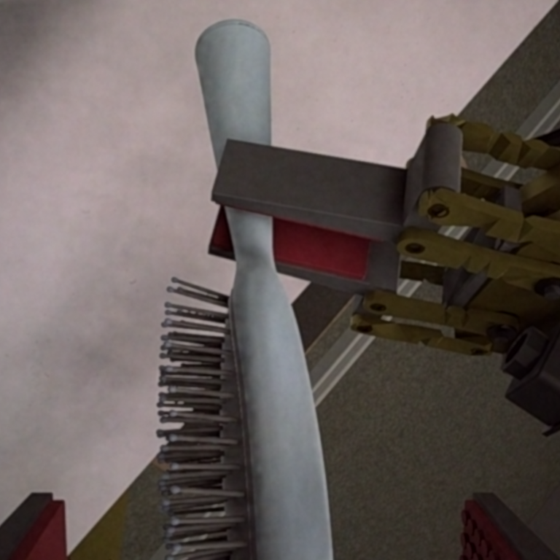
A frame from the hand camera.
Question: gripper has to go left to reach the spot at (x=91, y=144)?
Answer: yes

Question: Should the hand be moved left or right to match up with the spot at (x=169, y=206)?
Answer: left

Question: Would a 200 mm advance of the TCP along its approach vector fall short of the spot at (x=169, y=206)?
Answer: yes

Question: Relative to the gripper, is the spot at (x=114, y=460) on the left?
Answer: yes

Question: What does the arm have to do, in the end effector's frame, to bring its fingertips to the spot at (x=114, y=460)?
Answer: 98 mm to the left, 102 mm down and 267 mm forward

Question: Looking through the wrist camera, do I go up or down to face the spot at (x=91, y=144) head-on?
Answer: up

